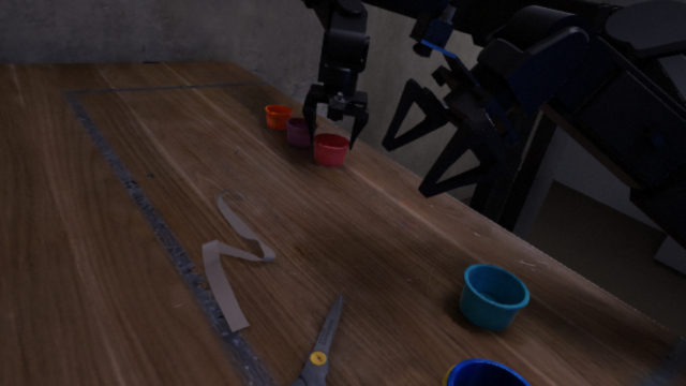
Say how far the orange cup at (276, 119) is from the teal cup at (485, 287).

54.9 cm

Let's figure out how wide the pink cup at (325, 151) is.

6.0 cm

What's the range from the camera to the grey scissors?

37.6 cm

